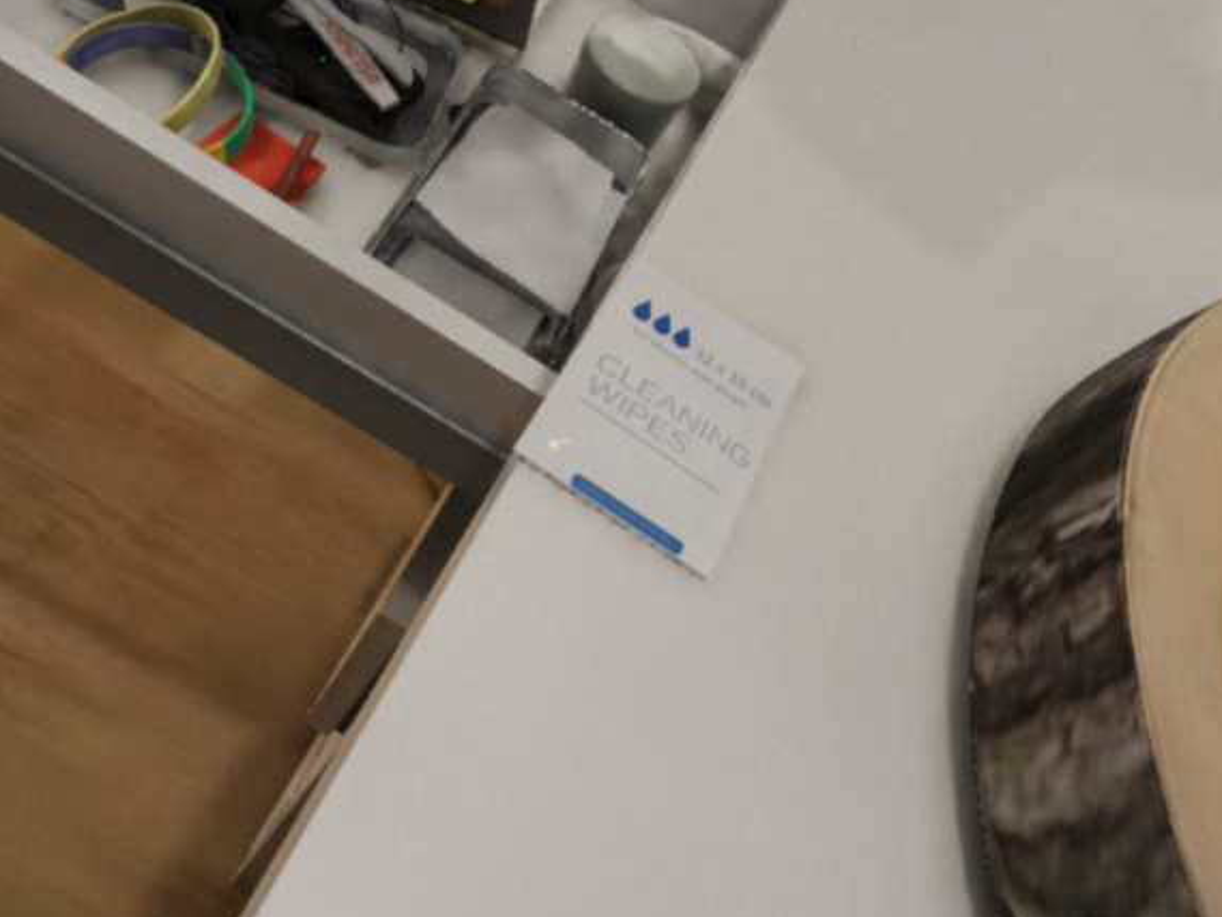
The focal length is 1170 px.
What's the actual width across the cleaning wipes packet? 5.4 cm.
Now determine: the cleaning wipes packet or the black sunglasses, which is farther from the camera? The black sunglasses.
